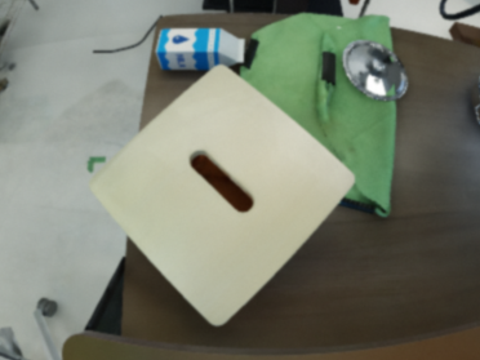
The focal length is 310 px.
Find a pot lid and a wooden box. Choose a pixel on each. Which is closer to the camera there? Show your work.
Pot lid: at (364, 72), depth ≈ 35.1 cm
Wooden box: at (276, 158), depth ≈ 22.5 cm
Depths: 22.5 < 35.1
Closer: wooden box
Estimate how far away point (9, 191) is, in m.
1.13
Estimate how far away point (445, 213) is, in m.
0.30
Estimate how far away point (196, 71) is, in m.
0.38
